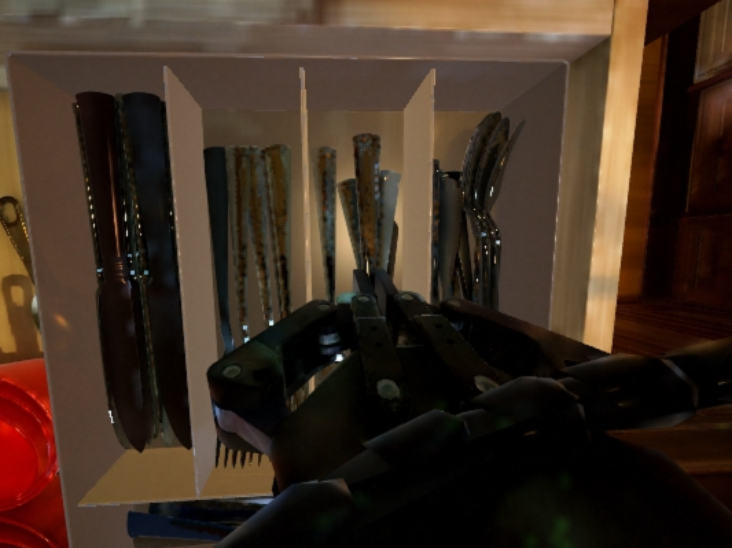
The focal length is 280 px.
[INFO] alignment offset from the gripper's centerline to the table knife seen at <98, 256>: Left: 16.9 cm and up: 1.3 cm.
[INFO] the teaspoon seen at <489, 154> side relative to gripper (left/right): Right.
[INFO] distance from camera to the table knife seen at <98, 256>: 18.1 cm.
